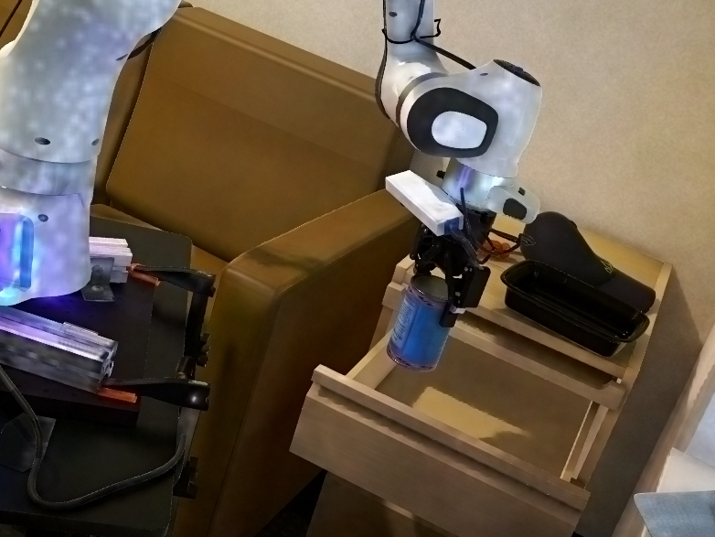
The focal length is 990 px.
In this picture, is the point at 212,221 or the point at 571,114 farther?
the point at 212,221

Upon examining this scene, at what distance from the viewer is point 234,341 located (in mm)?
1477

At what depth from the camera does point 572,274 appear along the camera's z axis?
5.311 ft

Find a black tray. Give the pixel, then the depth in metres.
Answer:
[586,313], 1.565 metres

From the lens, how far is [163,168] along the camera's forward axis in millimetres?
2100

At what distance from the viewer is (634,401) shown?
201.0cm

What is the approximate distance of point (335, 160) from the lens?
1.966 meters

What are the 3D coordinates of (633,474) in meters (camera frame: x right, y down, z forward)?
(0.572, 0.427, 2.055)

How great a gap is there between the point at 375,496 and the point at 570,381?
405mm

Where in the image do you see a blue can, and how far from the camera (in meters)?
[414, 353], 1.354 meters

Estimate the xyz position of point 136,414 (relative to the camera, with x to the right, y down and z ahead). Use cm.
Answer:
(-21.4, 14.2, 97.7)

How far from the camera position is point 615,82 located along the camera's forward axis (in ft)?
6.094

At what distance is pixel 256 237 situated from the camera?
79.89 inches

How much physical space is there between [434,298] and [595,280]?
16.94 inches

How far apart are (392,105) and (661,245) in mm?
869

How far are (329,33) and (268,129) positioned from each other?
0.256 metres

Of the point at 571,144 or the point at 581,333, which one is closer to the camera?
the point at 581,333

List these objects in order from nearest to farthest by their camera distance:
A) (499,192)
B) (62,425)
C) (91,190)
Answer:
1. (62,425)
2. (91,190)
3. (499,192)

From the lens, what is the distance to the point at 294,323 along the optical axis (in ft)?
5.026
